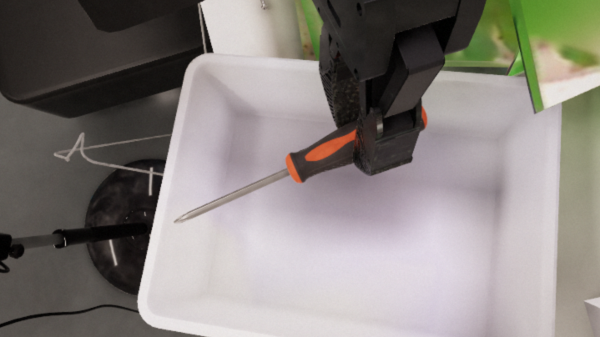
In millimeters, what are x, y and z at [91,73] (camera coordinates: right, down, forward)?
(-492, -224, 1183)

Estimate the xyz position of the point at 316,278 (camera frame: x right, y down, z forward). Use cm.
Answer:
(1.6, 10.3, 47.3)

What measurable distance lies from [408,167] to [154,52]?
0.86m

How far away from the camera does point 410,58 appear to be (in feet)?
0.71

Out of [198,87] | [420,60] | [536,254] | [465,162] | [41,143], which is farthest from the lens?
[41,143]

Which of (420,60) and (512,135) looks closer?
(420,60)

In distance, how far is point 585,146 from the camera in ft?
1.56

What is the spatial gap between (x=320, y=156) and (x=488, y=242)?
0.672ft

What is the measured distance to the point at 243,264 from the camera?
48.4 cm

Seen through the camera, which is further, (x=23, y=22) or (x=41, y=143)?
(x=41, y=143)

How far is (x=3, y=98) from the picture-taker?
5.085 ft

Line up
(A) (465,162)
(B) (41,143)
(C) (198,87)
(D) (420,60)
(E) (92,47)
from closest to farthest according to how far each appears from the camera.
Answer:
1. (D) (420,60)
2. (C) (198,87)
3. (A) (465,162)
4. (E) (92,47)
5. (B) (41,143)

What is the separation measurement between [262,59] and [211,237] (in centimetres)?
17.9

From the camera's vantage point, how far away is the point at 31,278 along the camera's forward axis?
1.50 meters

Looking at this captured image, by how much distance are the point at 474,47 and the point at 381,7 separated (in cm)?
29.3

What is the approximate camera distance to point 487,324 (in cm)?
44.3

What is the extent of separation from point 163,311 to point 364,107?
23.9cm

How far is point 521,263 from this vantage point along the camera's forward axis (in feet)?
1.29

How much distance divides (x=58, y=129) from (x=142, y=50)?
1.732ft

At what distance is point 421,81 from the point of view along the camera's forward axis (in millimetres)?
232

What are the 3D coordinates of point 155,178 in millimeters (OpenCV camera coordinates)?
(-416, 28, 1447)

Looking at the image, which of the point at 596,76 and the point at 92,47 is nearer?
the point at 596,76

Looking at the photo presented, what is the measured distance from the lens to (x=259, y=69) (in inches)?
17.03
